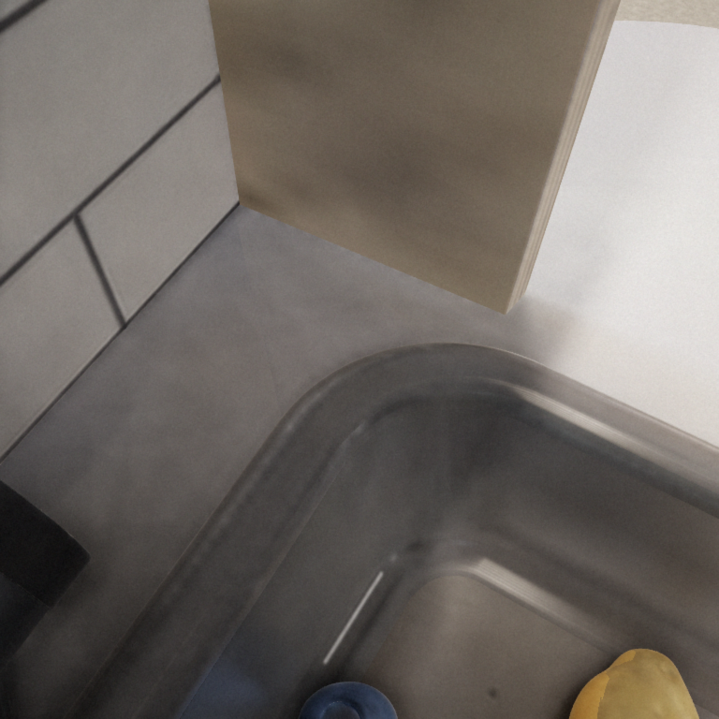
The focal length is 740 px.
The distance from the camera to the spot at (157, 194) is 6.1 inches.
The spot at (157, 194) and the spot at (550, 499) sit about 4.3 inches from each other.
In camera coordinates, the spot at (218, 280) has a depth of 6.9 inches.
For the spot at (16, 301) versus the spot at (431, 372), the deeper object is the spot at (431, 372).
